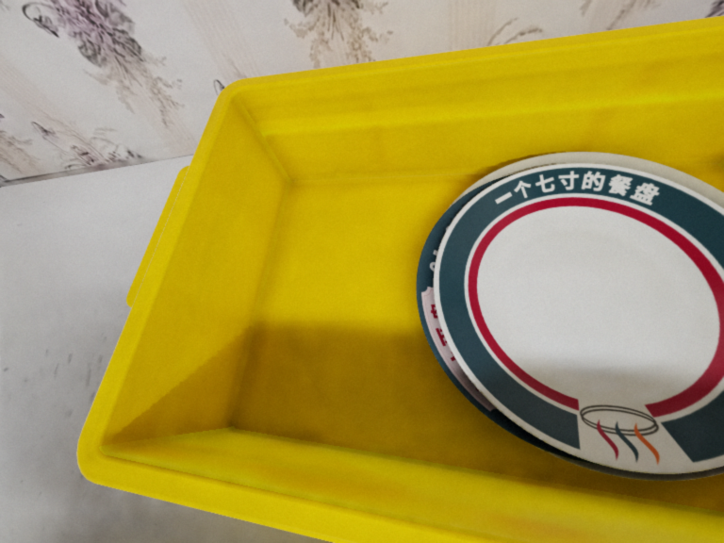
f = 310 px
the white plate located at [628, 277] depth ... 19 cm
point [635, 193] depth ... 20 cm
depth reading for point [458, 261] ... 20 cm
